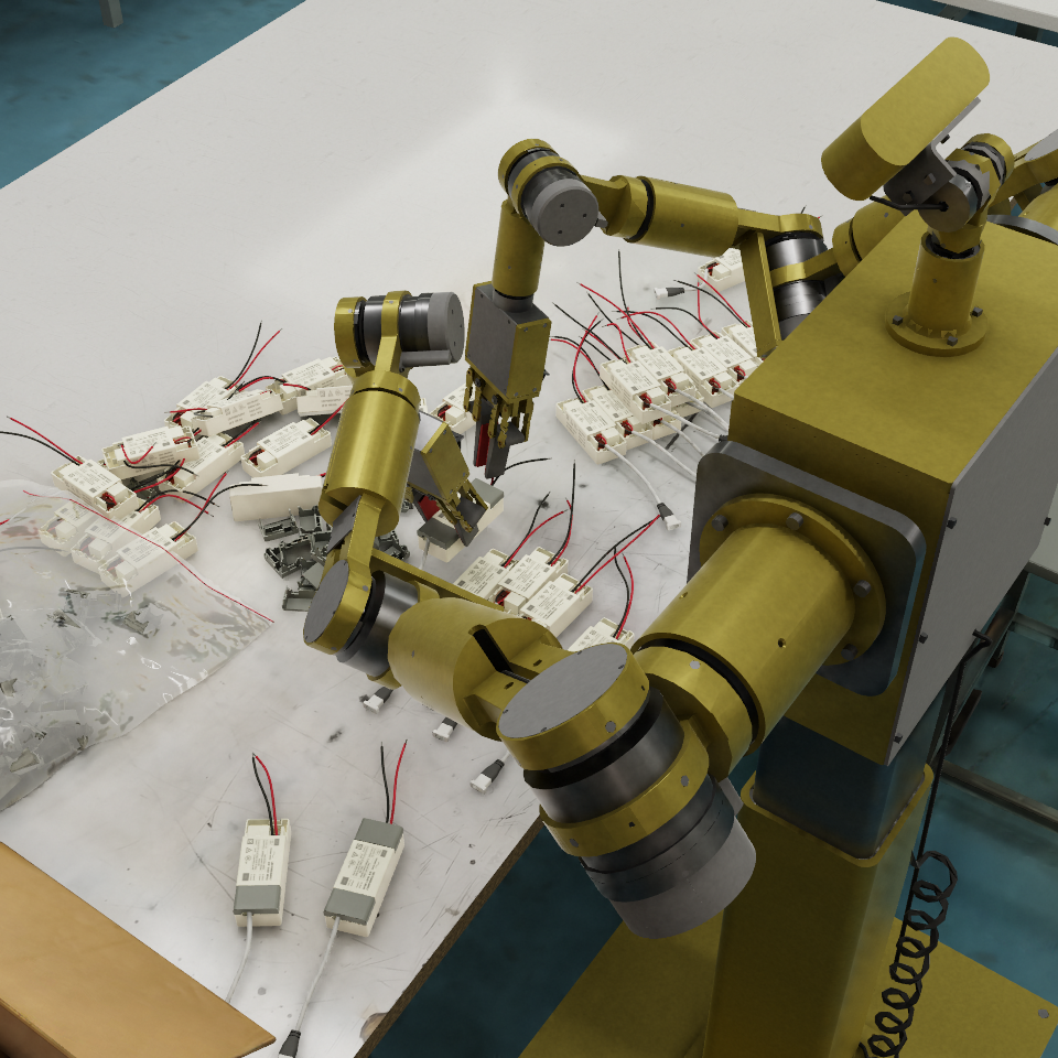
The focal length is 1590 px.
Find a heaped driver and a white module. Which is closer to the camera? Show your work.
Heaped driver: pixel (133, 463), depth ≈ 177.9 cm
White module: pixel (265, 835), depth ≈ 146.1 cm
Compare the depths: 146.1 < 177.9
Closer: white module
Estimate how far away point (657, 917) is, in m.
0.947
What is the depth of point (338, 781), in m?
1.540
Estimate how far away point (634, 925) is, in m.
0.964
